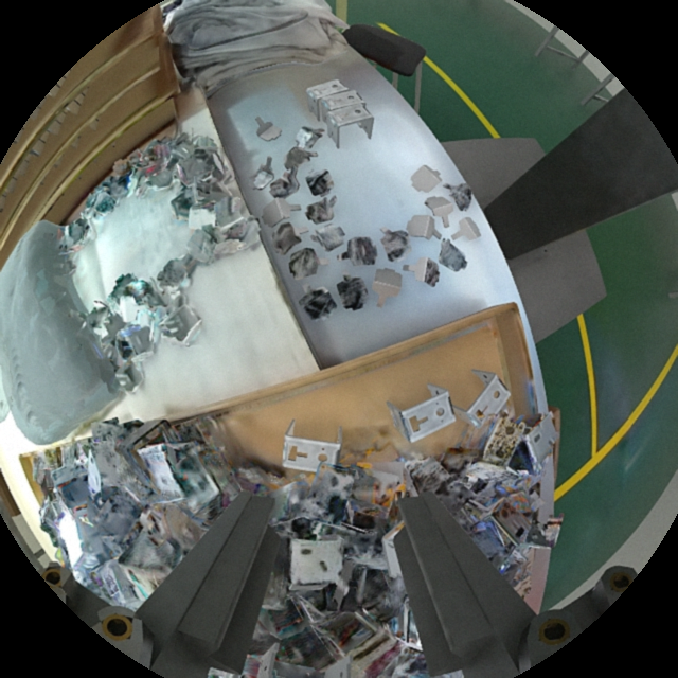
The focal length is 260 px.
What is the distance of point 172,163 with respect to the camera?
0.164 meters

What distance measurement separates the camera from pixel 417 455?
7.00 inches

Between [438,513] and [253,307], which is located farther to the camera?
[253,307]

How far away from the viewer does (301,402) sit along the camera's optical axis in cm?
17.4

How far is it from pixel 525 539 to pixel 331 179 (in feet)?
1.089

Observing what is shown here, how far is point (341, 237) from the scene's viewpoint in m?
0.193

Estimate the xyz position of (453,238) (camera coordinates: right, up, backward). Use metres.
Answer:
(0.095, 0.083, -0.193)

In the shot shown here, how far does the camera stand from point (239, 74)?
7.19 inches

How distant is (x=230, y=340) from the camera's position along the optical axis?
0.177 meters

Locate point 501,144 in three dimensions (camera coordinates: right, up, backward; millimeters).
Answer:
(473, 566, -511)

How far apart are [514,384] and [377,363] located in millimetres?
117

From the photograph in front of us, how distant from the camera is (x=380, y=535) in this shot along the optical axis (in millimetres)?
143

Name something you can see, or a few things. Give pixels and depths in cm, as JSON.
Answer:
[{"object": "crumpled cloth", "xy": [249, 58], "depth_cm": 17.1}]

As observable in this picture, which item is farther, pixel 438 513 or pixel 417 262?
pixel 417 262

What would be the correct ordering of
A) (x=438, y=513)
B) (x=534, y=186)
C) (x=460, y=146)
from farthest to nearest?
1. (x=460, y=146)
2. (x=534, y=186)
3. (x=438, y=513)

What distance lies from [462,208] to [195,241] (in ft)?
0.715

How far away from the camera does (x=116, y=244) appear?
0.176m

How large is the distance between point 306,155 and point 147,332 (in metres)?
0.198
